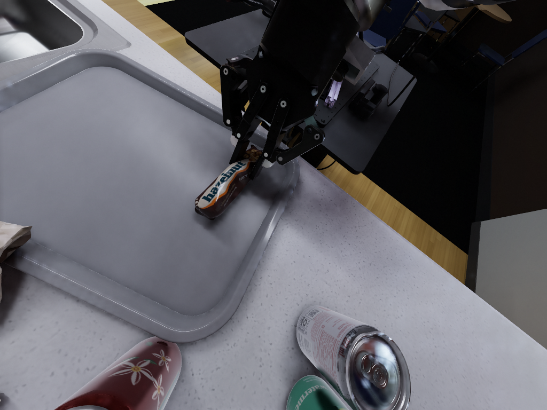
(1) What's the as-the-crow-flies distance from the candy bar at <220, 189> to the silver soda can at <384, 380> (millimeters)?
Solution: 223
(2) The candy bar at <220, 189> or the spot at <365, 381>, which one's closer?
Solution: spot at <365, 381>
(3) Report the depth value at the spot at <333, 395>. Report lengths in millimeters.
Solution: 163
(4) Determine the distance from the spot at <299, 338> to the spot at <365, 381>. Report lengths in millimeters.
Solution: 86
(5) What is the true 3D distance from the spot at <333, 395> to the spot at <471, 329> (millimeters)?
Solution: 286
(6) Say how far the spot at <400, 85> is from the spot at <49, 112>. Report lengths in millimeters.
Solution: 949
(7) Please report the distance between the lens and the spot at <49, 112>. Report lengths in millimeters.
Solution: 232
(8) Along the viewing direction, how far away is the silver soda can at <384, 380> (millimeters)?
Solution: 121
